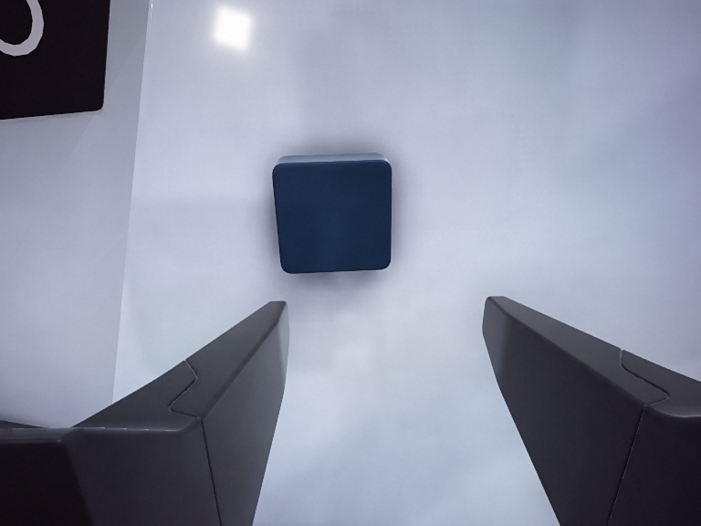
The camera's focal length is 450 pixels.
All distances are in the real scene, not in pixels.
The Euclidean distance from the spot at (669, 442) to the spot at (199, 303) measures 5 inches.
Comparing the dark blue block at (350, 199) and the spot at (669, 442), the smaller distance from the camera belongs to the spot at (669, 442).
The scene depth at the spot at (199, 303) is 6 inches.
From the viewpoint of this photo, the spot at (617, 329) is 6 inches away.
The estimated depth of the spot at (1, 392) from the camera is 8 inches.
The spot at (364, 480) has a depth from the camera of 7 inches.
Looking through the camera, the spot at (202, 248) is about 5 inches away.
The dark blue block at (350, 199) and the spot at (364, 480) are 5 inches apart.
